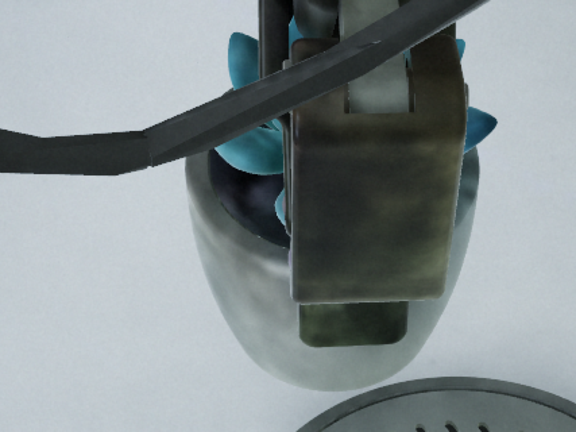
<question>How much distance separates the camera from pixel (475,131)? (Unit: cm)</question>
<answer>39.5</answer>
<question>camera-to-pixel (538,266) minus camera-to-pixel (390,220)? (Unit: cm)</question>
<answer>21.5</answer>
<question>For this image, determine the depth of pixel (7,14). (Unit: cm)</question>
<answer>61.4</answer>
